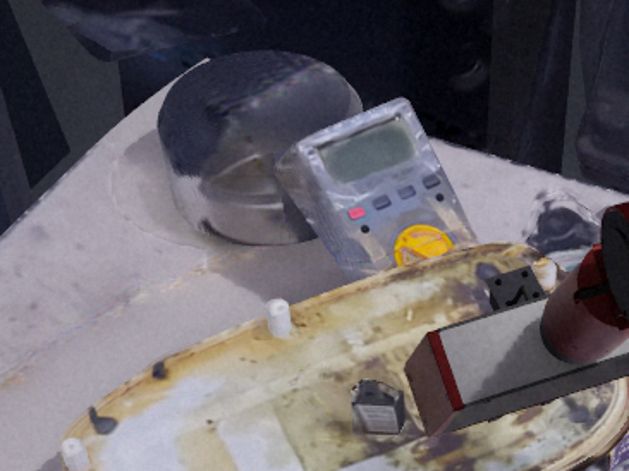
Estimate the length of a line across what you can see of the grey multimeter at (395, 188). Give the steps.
Actual size ≈ 9.8 cm
Edge pixels: (313, 230), (441, 166)
Apparent size = sqrt((441 - 313)^2 + (230 - 166)^2) = 143 px
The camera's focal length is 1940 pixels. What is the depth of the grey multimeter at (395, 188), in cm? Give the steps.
Depth = focal length * actual size / apparent size = 1940 * 9.8 / 143 = 133.0 cm
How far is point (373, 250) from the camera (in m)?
1.31
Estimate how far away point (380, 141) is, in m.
1.33
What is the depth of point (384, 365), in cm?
125.5
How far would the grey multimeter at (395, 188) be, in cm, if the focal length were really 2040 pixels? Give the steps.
Depth = focal length * actual size / apparent size = 2040 * 9.8 / 143 = 139.8 cm
